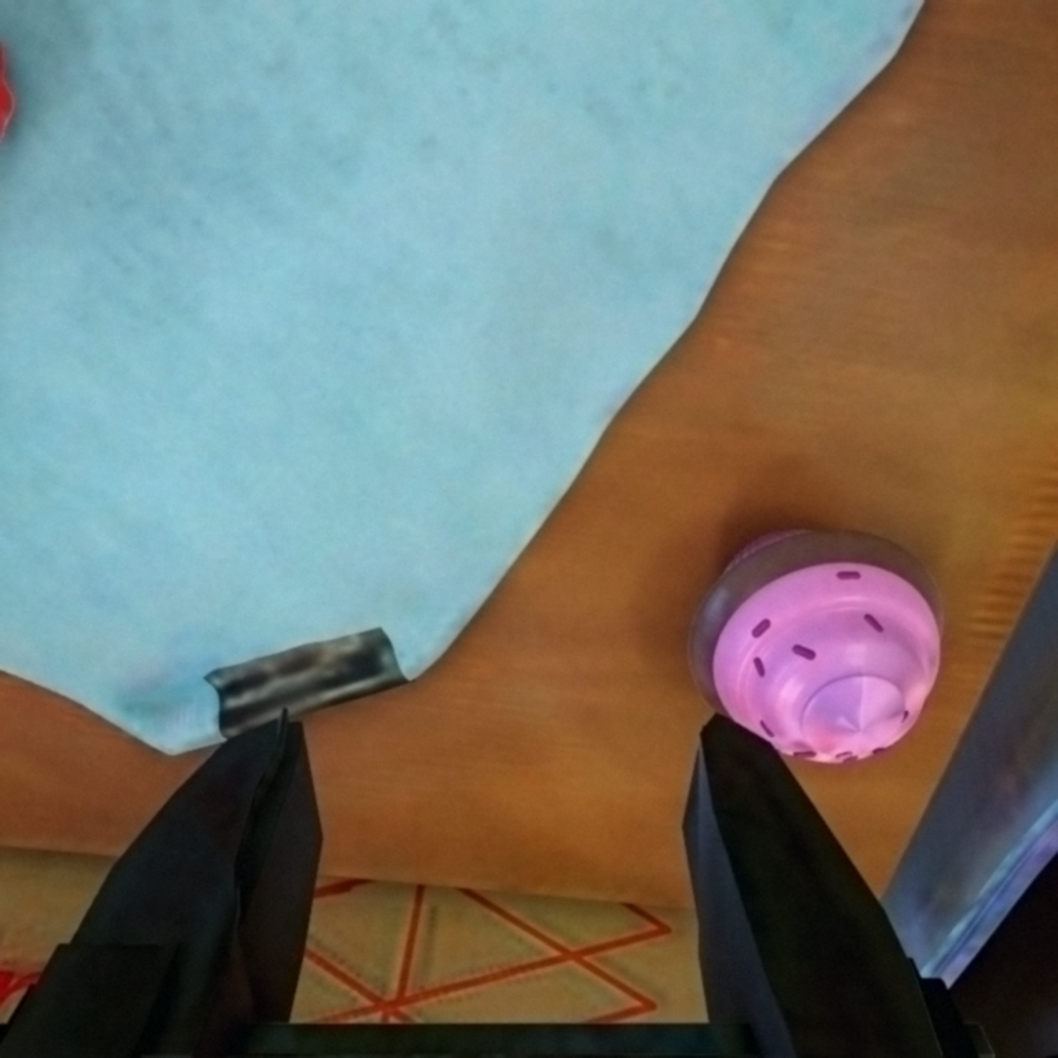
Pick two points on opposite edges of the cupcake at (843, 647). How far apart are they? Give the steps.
True size ≈ 4.8 cm
Endpoints: (694, 617), (938, 666)
Size in the image = √((938 − 694)² + (666 − 617)²) = 249 px
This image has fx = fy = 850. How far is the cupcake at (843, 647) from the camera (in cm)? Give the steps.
Depth = focal length × true size ÷ size in the image = 850 × 4.8 ÷ 249 = 16.4 cm
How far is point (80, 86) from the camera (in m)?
0.148
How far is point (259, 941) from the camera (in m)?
0.091
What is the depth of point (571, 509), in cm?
19.2
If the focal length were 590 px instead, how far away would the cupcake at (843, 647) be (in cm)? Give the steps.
Depth = focal length × true size ÷ size in the image = 590 × 4.8 ÷ 249 = 11.4 cm
